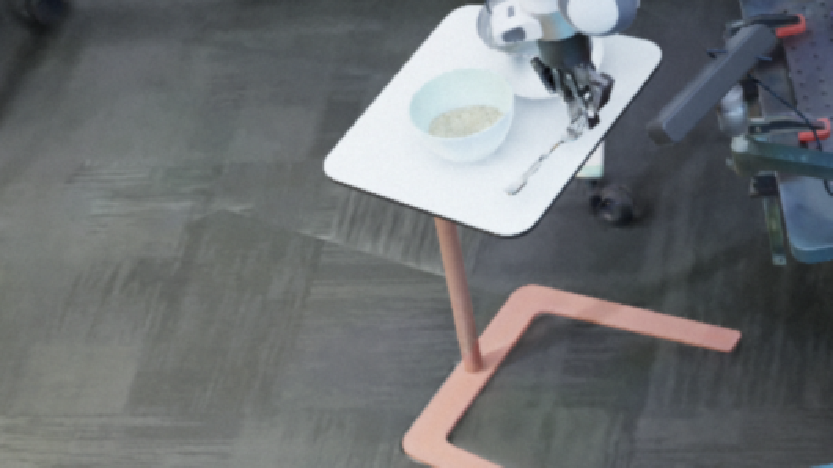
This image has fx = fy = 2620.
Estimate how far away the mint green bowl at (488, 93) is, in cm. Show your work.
Real size ≈ 15.0 cm
Edge pixels: (407, 115), (511, 115)
Size in pixels = 511 − 407 = 104 px
Distance from the camera = focal length × real size / size in pixels = 2620 × 15.0 / 104 = 377.9 cm
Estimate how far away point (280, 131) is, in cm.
480.3
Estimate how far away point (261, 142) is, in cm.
479.3
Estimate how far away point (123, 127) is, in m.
4.921
